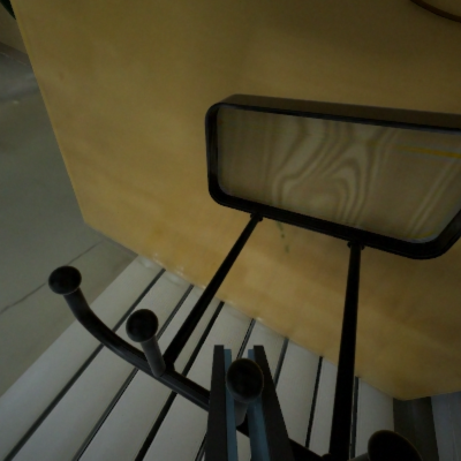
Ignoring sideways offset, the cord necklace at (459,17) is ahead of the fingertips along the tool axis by 134 mm.
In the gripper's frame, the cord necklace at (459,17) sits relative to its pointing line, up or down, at 154 mm up.
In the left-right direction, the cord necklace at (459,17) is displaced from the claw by 147 mm right.
